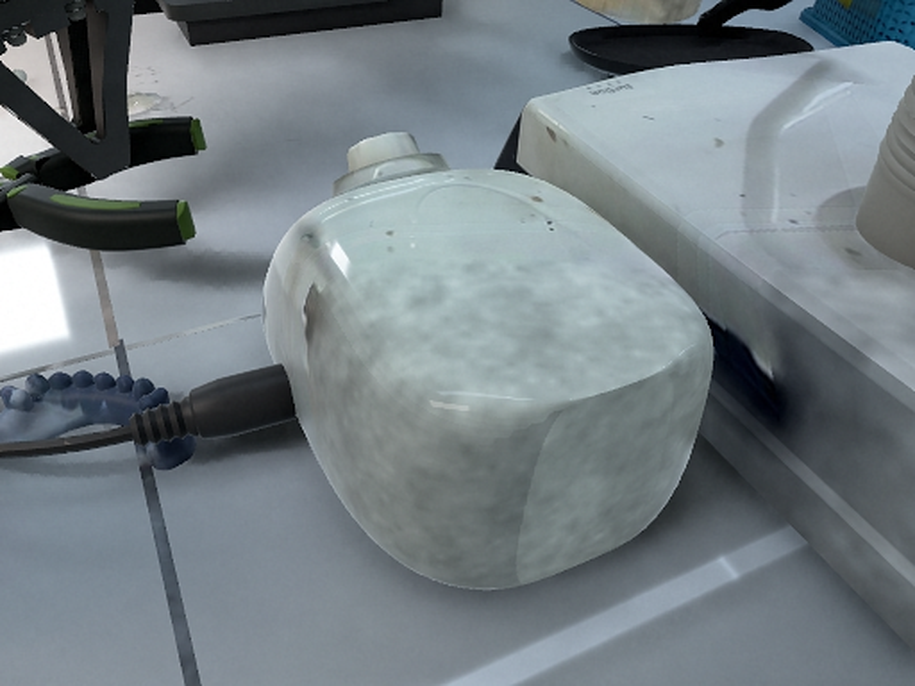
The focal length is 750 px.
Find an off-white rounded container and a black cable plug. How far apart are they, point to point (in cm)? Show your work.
Off-white rounded container: pixel (554, 384), depth ≈ 15.7 cm
Black cable plug: pixel (209, 402), depth ≈ 20.7 cm
Offset in the image plane ≈ 8.9 cm
Depth offset = 20.7 − 15.7 = 5.0 cm
Straight-line distance = √(offset in the image plane² + depth offset²) = √(8.9² + 5.0²) = 10.2 cm
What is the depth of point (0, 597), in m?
0.187
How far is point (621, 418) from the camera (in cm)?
16.5
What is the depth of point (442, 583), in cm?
19.4
